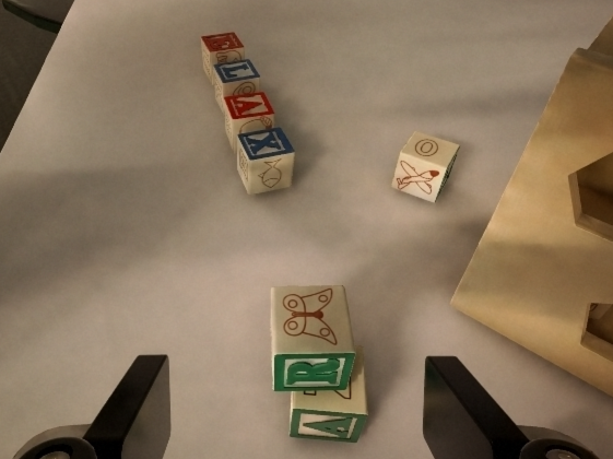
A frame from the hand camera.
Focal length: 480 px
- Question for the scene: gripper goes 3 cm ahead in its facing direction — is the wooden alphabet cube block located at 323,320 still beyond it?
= yes
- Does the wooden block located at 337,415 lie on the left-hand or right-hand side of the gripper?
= right
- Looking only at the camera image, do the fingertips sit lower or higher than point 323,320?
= lower
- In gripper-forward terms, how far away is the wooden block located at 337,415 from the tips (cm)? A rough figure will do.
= 6
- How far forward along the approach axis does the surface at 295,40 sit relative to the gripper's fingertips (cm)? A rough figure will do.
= 38
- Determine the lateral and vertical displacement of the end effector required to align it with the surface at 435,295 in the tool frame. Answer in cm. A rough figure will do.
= right: 8, then down: 2
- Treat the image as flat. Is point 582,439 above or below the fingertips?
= below
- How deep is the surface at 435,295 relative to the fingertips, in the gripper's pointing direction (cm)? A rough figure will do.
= 14
